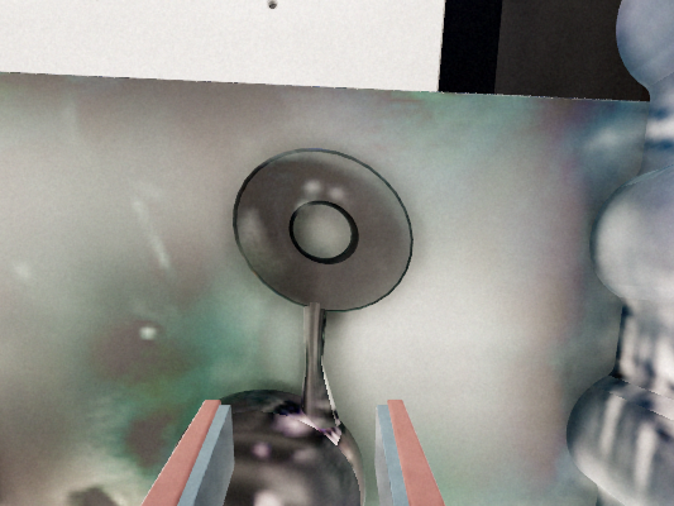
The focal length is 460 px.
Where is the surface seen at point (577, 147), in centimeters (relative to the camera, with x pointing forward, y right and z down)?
(17.0, 8.9, -3.9)

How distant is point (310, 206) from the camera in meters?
0.172

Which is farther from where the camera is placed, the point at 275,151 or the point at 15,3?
the point at 15,3

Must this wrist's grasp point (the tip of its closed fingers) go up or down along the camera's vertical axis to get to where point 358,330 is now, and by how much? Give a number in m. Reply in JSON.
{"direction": "up", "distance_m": 0.020}

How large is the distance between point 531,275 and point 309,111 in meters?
0.104

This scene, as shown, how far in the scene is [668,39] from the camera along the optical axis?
145 millimetres

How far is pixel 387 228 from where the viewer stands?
0.165 meters

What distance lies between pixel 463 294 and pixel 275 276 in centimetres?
7.3

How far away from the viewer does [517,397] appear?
183mm

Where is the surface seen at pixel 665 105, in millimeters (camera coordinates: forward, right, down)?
(159, 113, -51)

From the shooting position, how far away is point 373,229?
16.5 cm

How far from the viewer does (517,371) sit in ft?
0.597

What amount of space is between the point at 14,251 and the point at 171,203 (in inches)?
2.49

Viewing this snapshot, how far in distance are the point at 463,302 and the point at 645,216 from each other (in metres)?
0.066

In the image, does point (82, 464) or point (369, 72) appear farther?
point (369, 72)

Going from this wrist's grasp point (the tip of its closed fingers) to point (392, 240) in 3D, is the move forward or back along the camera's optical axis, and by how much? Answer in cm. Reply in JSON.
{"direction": "forward", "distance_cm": 4.1}

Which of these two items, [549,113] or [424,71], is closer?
[549,113]

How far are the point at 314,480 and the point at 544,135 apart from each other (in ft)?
0.486

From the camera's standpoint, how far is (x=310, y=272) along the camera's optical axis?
0.549 ft

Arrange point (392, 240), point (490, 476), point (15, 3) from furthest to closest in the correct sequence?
point (15, 3), point (490, 476), point (392, 240)

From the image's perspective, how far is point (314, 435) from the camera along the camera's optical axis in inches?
6.44

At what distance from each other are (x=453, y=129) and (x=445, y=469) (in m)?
0.135

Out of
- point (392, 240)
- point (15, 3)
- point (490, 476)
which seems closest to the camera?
point (392, 240)

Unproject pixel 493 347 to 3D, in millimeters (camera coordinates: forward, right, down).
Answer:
(180, 62, 37)

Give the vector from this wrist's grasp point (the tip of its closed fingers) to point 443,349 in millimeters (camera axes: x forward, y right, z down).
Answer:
(55, 51, -12)

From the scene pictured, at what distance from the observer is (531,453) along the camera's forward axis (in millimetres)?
187

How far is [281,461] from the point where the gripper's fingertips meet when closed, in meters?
0.039
